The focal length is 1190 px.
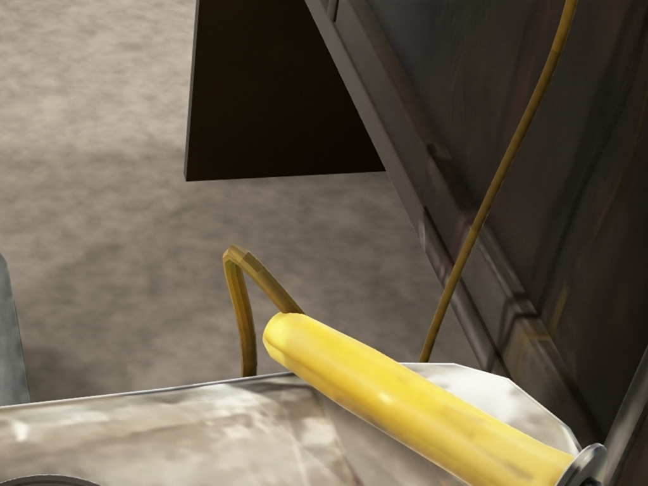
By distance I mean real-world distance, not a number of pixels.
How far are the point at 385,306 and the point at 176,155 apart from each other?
0.425 m

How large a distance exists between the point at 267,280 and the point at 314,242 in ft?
4.352

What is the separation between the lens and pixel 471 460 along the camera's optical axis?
30.1 centimetres

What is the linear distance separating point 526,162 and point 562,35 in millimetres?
159

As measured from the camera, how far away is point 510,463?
296 millimetres

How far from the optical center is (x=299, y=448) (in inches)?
12.68

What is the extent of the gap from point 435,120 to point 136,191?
0.946 meters

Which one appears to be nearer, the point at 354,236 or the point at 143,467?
the point at 143,467

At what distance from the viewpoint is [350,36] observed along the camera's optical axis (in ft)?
3.090

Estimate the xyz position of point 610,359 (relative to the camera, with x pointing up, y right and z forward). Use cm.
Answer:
(-6.0, 14.7, 61.1)

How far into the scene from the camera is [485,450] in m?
0.300

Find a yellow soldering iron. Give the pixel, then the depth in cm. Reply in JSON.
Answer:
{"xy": [340, 366], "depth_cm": 32.3}

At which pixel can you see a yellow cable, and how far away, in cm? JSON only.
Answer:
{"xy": [493, 192], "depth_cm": 60.6}

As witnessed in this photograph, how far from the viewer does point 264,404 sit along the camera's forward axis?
333 millimetres

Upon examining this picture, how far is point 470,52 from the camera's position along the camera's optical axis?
754mm

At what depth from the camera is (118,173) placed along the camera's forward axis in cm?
172.8

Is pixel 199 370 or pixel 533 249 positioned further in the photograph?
pixel 199 370

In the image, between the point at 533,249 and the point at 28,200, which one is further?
the point at 28,200

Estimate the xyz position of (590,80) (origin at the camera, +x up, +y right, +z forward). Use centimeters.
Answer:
(8.4, 13.7, 61.1)
